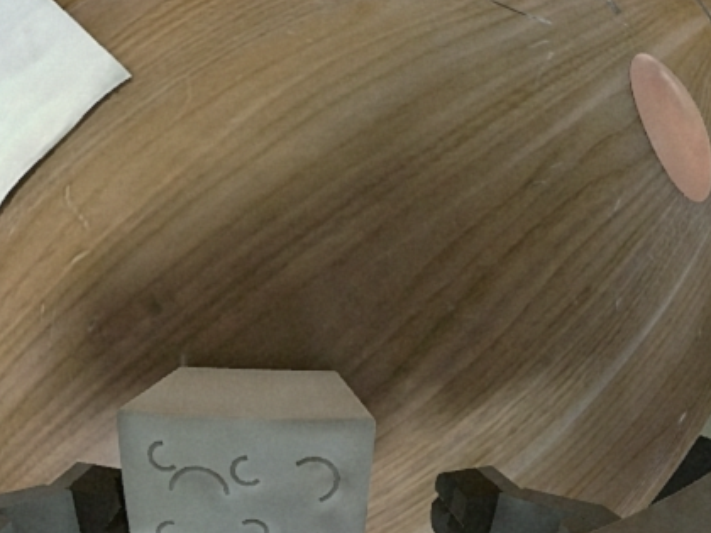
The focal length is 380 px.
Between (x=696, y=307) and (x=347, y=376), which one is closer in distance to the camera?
(x=347, y=376)

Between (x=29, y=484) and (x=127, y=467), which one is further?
(x=29, y=484)

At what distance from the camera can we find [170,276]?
11.5cm

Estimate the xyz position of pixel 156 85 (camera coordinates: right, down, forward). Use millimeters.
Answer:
(-71, -71, 119)

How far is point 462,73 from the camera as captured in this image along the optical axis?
144 mm

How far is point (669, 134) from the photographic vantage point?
163mm

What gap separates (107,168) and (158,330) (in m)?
0.062

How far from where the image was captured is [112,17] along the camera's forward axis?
118 millimetres

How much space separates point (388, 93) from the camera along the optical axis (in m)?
0.136

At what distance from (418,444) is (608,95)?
199mm

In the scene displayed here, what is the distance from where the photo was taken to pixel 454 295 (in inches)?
5.26

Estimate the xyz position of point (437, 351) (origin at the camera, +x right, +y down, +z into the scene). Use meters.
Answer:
(0.029, 0.029, 0.131)

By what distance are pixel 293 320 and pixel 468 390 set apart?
6.9 cm

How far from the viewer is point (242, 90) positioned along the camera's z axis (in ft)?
0.411

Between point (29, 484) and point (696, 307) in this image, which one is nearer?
point (29, 484)

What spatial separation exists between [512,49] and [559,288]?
11.0cm

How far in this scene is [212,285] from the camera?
117mm

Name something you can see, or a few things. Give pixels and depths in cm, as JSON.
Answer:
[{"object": "pink round plate", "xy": [655, 90], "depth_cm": 16.5}]
